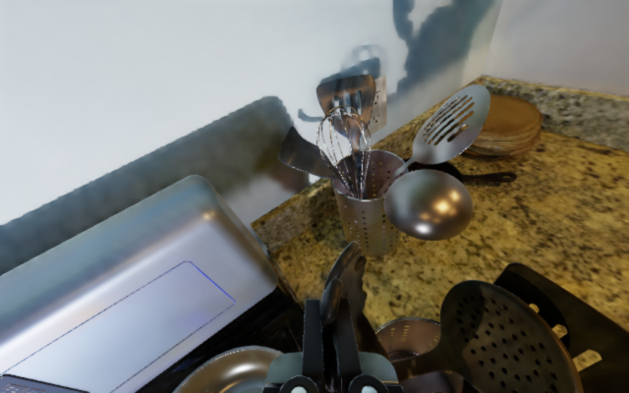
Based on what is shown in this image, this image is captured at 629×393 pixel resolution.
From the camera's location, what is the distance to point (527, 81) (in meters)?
0.554

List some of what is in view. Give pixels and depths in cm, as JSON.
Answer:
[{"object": "silver ladle", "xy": [423, 215], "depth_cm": 21.8}, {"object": "dark slotted spoon", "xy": [476, 327], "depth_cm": 16.4}, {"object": "slotted steel spoon", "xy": [454, 149], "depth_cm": 24.8}]

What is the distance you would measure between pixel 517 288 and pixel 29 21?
43.9cm

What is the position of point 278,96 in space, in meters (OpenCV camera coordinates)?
(-0.057, -0.158, 0.343)

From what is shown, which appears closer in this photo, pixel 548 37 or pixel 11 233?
pixel 11 233

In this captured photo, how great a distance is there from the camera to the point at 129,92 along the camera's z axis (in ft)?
0.812

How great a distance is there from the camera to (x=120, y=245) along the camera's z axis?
0.208 meters

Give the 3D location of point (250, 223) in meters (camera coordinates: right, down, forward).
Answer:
(-0.133, 0.056, 0.448)

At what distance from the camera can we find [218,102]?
0.302 meters

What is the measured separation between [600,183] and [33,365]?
0.878 meters

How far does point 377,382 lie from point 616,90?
30.21 inches

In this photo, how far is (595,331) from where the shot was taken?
11.0 cm

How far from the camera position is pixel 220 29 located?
262 mm

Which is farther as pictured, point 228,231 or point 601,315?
point 228,231

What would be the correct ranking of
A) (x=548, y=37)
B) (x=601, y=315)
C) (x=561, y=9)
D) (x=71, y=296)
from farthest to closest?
(x=548, y=37)
(x=561, y=9)
(x=71, y=296)
(x=601, y=315)

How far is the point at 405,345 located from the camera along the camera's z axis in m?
0.300

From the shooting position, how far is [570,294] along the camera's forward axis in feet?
0.381

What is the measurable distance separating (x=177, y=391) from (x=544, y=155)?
84.3 cm
